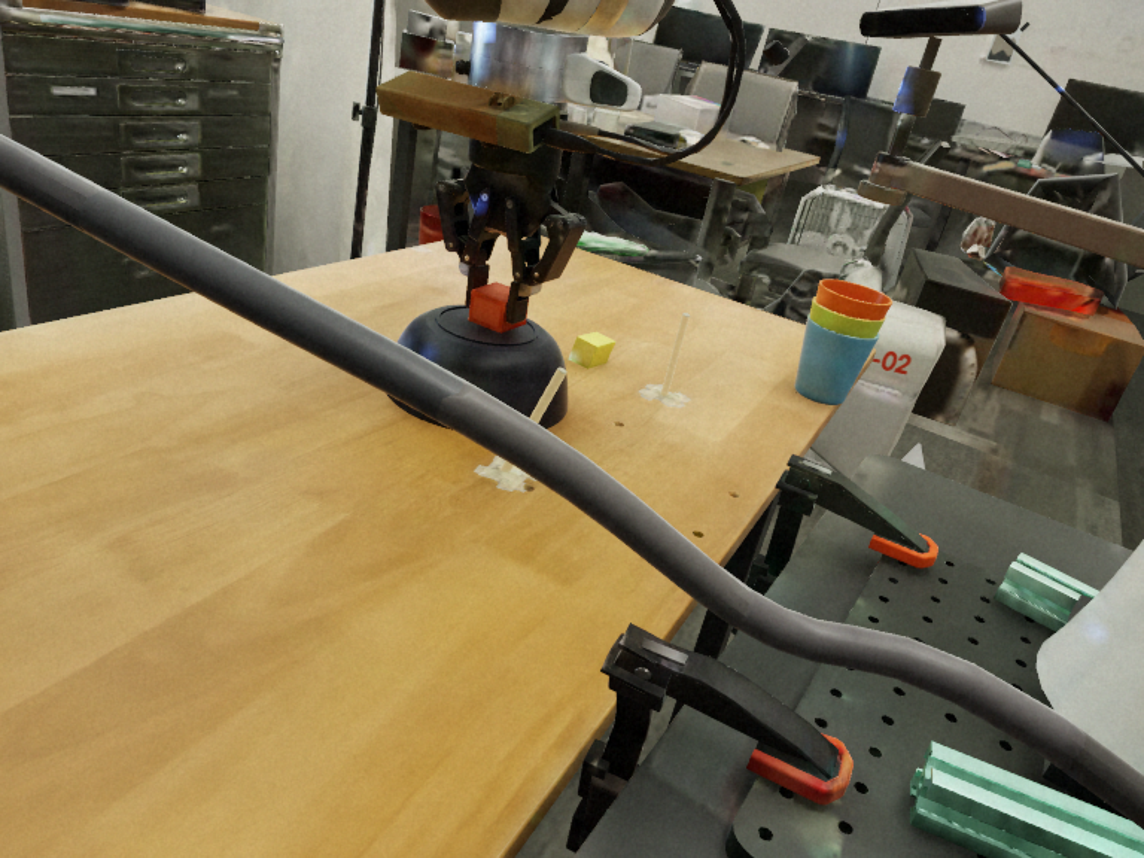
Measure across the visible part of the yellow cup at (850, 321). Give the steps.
Real size ≈ 7.3 cm
Endpoints: (810, 310), (878, 330)
Size in the image = sqrt((878 - 810)^2 + (330 - 310)^2) = 71 px
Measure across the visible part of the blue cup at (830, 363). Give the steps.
Real size ≈ 6.5 cm
Endpoints: (799, 355), (860, 371)
Size in the image = sqrt((860 - 799)^2 + (371 - 355)^2) = 63 px
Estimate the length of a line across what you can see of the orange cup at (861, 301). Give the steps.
Real size ≈ 7.4 cm
Endpoints: (818, 291), (889, 309)
Size in the image = sqrt((889 - 818)^2 + (309 - 291)^2) = 73 px
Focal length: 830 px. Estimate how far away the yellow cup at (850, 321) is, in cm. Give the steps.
Distance = focal length * real size / size in the image = 830 * 7.3 / 71 = 85.3 cm
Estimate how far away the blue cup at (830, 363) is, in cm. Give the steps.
Distance = focal length * real size / size in the image = 830 * 6.5 / 63 = 85.6 cm
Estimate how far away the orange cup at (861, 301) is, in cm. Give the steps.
Distance = focal length * real size / size in the image = 830 * 7.4 / 73 = 84.1 cm
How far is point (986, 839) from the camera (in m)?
0.33
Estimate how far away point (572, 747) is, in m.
0.42
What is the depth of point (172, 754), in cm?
36.9
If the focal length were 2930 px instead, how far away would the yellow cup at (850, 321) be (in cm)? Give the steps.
Distance = focal length * real size / size in the image = 2930 * 7.3 / 71 = 301.3 cm
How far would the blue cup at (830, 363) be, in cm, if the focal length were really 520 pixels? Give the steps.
Distance = focal length * real size / size in the image = 520 * 6.5 / 63 = 53.7 cm
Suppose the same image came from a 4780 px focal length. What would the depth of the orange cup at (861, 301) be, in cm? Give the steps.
Distance = focal length * real size / size in the image = 4780 * 7.4 / 73 = 484.5 cm
